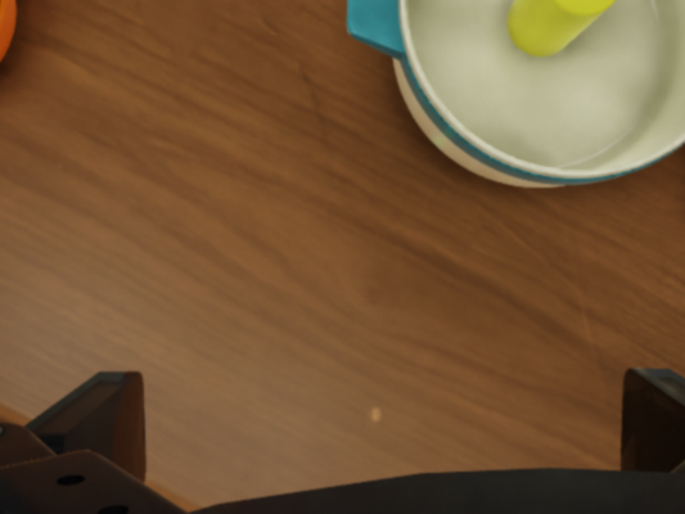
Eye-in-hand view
i need the depth for the spot at pixel 445,348
Answer:
That's 0.317 meters.
The spot at pixel 589,324 is how far from the camera?
Answer:
The camera is 0.319 meters from the spot at pixel 589,324.
Distance of the spot at pixel 40,463 from the lens?
Answer:
0.074 meters from the camera.
